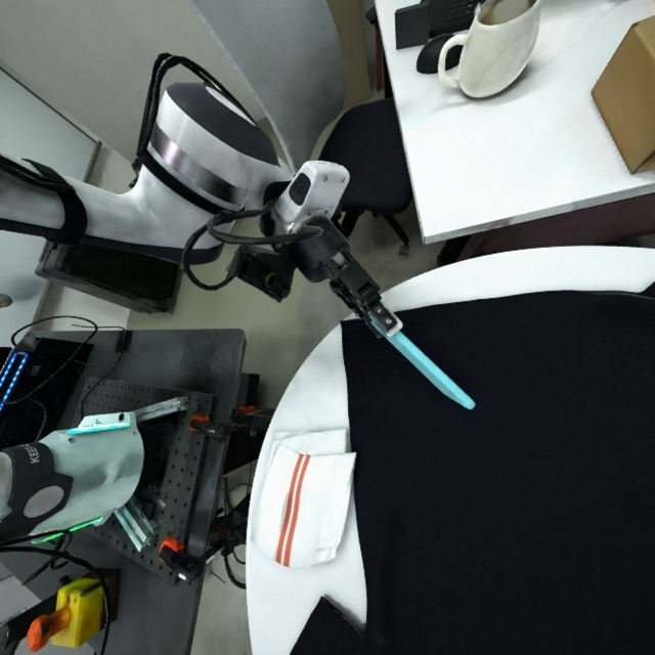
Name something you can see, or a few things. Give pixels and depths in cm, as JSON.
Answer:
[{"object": "white folded cloth", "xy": [289, 531], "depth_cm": 33.5}, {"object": "phone", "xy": [421, 358], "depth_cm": 23.9}, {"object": "cream-white vessel", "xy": [505, 37], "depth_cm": 35.7}, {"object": "dark grey box", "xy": [409, 35], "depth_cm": 52.6}]

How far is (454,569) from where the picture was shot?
28.0cm

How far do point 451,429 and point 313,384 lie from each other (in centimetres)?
23.3

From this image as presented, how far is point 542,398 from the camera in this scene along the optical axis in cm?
29.1

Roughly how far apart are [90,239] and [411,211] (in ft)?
4.579

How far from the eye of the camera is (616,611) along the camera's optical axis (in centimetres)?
23.0

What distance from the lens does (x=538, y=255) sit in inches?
13.30

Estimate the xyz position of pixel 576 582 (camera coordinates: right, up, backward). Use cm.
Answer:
(27.9, -28.6, -24.3)

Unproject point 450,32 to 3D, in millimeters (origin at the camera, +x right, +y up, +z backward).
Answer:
(290, 694, -510)

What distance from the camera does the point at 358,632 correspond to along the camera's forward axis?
29.6 cm

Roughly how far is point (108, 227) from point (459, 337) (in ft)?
1.450

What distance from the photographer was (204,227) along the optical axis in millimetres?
172

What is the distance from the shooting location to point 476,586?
270 mm

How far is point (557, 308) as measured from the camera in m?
0.309

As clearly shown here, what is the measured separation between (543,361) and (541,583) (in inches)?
10.23

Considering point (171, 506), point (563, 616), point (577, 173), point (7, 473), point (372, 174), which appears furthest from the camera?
point (372, 174)

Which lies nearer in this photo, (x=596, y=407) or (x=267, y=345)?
(x=596, y=407)

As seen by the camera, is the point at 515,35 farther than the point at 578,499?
Yes
